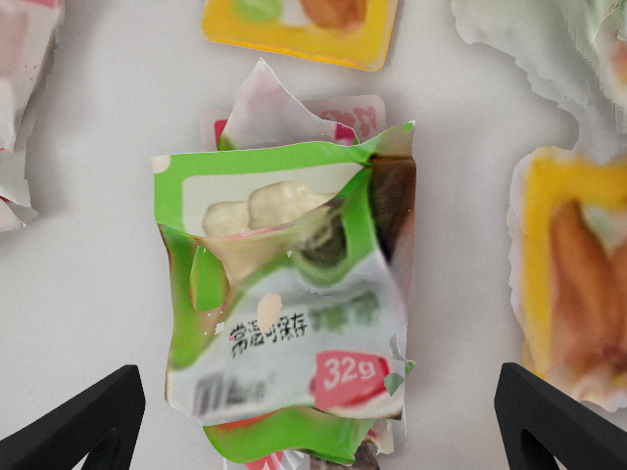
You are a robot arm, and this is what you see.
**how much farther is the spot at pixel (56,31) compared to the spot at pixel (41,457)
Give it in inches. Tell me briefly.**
Around 4.6 inches deeper.

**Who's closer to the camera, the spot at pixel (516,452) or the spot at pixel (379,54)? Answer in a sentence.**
That's the spot at pixel (516,452).

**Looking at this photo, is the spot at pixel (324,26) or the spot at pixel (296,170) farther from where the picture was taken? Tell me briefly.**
The spot at pixel (324,26), I'd say.

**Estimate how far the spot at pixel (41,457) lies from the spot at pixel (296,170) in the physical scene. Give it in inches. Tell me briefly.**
Approximately 4.0 inches.

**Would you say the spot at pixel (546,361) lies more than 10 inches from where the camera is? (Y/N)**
N

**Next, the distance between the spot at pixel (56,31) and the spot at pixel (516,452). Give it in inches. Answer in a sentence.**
It's about 8.9 inches.

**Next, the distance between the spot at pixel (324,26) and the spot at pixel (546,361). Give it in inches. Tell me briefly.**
Estimated: 6.4 inches.

